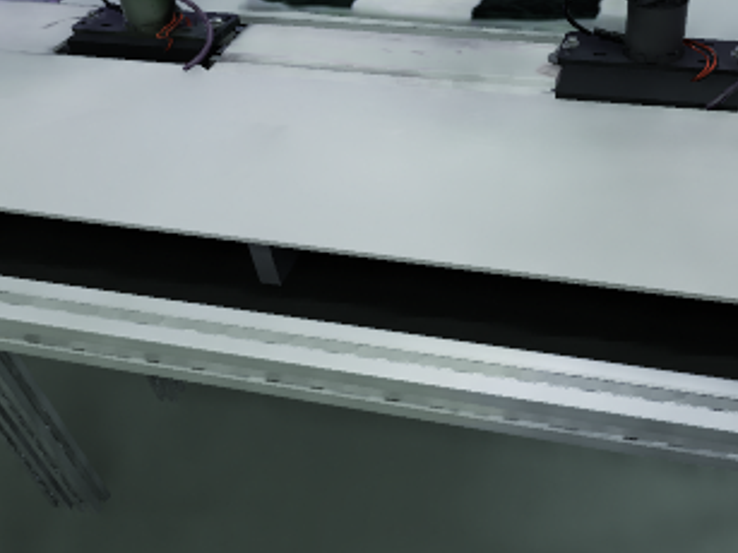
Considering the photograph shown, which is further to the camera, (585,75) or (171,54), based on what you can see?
(171,54)

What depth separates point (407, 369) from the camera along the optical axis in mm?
569

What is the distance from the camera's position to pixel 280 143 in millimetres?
781

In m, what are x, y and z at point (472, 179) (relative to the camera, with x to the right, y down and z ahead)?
(0.095, -0.088, 0.693)

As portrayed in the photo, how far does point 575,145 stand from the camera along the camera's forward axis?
2.326 ft

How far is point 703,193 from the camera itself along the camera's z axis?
63.1 centimetres

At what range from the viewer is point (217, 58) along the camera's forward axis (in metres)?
0.97

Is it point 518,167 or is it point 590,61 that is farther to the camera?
point 590,61

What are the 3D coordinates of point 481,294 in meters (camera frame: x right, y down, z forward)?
(0.101, 0.015, 0.681)

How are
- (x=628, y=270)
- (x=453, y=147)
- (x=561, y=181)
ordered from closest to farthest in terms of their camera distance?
1. (x=628, y=270)
2. (x=561, y=181)
3. (x=453, y=147)

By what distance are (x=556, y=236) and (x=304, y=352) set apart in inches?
8.53

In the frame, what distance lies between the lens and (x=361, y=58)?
2.994ft

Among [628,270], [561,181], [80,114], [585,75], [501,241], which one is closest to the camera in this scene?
[628,270]

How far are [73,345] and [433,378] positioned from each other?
0.31 meters

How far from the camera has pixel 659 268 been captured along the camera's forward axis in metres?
0.57

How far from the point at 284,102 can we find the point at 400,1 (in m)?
0.27

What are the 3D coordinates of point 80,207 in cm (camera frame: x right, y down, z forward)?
(-24.9, -6.3, 74.4)

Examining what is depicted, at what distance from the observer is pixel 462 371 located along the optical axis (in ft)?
1.89

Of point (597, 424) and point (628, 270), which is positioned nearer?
point (597, 424)

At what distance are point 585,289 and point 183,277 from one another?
0.37 m

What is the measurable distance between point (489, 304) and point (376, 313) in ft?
0.32

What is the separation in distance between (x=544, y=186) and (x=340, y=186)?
0.599ft

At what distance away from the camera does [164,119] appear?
2.777ft
